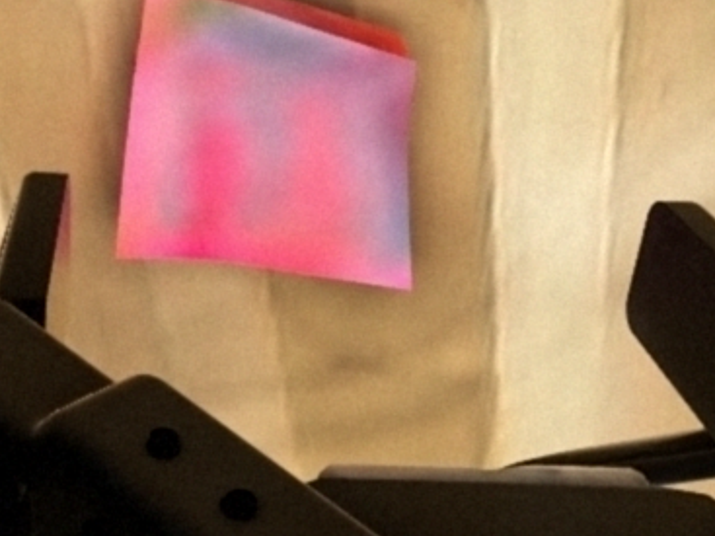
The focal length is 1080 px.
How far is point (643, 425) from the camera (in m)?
0.28
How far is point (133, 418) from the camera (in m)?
0.09
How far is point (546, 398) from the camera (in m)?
0.28
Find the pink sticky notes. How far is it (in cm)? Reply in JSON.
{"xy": [221, 174], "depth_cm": 22.2}
